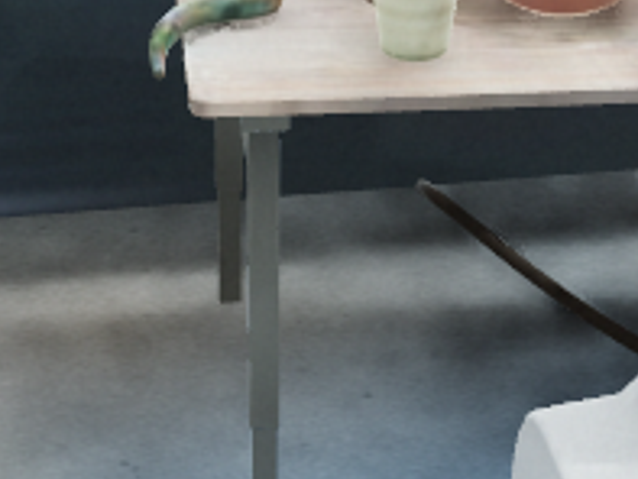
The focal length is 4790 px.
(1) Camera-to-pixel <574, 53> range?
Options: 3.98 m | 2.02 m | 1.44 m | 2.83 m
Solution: 3.98 m
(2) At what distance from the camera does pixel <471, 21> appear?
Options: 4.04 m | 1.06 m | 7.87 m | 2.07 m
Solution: 4.04 m
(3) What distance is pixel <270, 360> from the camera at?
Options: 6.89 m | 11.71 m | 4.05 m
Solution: 4.05 m
